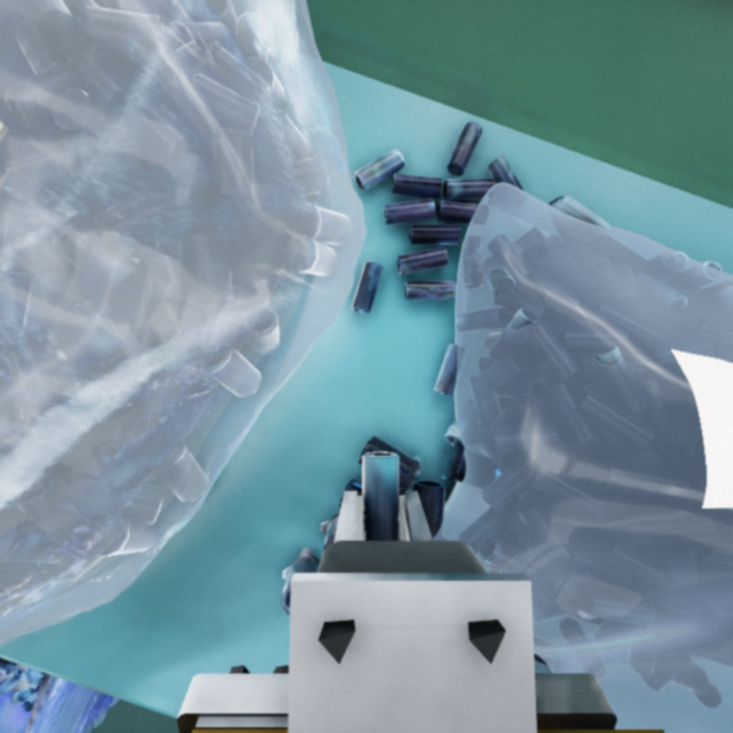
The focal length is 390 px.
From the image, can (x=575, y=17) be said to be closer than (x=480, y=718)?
No

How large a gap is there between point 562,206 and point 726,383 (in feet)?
0.415

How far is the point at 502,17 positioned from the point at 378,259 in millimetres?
200

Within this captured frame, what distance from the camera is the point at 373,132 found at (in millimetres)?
259

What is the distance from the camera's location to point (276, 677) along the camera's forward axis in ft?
0.222

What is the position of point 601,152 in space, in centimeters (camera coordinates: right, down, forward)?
(16.5, -14.9, 27.1)

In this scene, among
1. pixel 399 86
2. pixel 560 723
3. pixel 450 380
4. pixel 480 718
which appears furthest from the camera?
pixel 399 86

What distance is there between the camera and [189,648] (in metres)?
0.235

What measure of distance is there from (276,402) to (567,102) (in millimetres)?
290

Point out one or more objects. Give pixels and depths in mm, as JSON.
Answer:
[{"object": "tube", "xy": [458, 192], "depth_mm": 246}]

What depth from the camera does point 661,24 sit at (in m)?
0.278

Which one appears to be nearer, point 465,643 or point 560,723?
point 465,643

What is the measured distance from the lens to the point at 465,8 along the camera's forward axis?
275 mm

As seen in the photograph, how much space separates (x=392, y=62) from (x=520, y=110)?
0.315 ft

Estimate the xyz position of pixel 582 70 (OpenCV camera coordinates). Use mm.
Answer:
(153, -210, 274)

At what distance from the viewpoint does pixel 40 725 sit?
44.5 centimetres

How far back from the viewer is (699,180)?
27.1cm

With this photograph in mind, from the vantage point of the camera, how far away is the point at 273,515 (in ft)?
0.792
